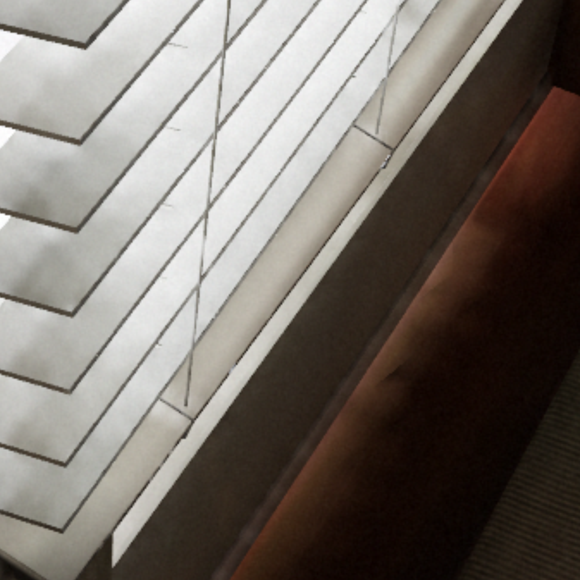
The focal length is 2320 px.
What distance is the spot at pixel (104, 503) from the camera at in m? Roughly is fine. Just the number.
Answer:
1.0
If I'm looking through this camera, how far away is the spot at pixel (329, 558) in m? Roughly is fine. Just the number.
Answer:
1.7
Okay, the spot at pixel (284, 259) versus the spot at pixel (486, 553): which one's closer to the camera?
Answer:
spot at pixel (284, 259)
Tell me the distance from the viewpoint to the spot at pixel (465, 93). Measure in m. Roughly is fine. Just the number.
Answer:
1.8
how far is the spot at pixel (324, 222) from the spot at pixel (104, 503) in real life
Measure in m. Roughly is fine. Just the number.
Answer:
0.2
